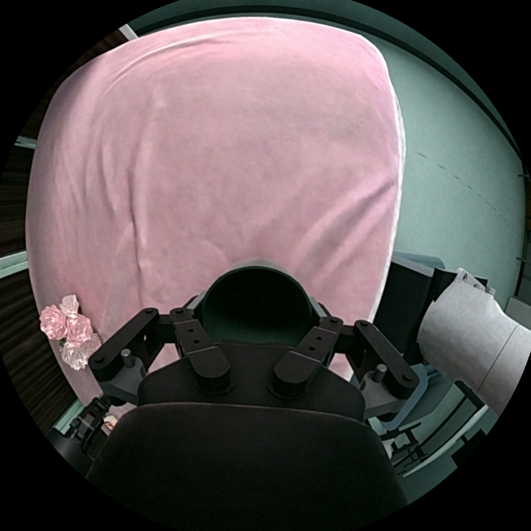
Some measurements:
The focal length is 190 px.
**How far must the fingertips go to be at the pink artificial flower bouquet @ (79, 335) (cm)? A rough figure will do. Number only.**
30

